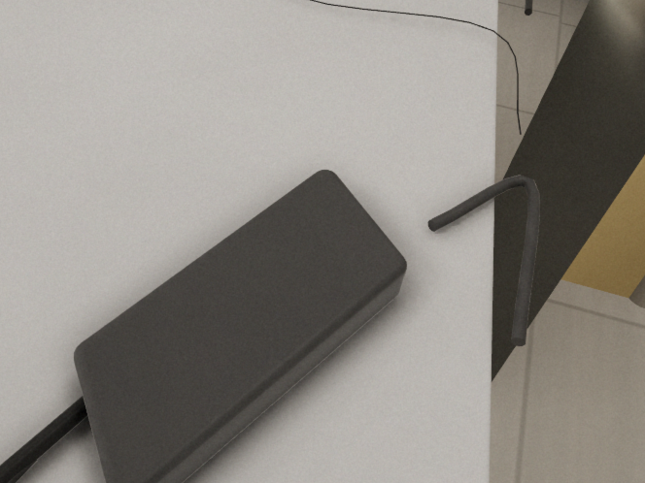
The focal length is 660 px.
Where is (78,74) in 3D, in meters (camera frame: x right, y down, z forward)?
(-0.091, -0.062, 0.246)

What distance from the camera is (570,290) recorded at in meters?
1.141

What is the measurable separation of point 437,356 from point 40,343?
0.336 ft

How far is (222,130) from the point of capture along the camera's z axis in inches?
9.10

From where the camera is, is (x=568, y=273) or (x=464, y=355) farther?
(x=568, y=273)

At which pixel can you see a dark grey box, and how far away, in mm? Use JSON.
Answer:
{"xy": [318, 247], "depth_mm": 178}

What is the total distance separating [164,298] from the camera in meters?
0.163

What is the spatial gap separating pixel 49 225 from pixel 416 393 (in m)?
0.116

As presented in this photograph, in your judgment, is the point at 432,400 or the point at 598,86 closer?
the point at 432,400

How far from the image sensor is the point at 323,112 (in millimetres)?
243

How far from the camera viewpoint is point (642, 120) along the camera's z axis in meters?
0.598

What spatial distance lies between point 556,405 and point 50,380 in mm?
948

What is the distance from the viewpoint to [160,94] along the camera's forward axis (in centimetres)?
24.2

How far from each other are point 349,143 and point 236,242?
7.3 cm

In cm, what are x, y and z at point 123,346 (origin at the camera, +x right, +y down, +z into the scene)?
(-4.6, 2.4, 15.3)

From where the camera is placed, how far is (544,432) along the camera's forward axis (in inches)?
37.62

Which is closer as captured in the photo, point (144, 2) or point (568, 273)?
point (144, 2)

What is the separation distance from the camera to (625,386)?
40.09 inches
